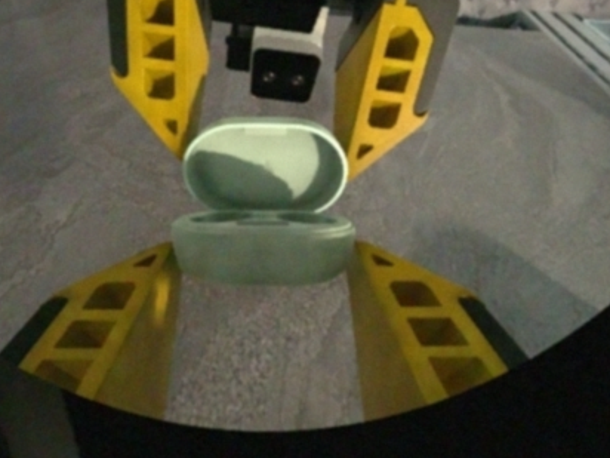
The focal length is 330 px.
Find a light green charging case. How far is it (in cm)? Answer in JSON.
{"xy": [239, 168], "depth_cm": 12.8}
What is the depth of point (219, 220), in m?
0.122
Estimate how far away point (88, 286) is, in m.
0.087
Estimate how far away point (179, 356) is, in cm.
15.9
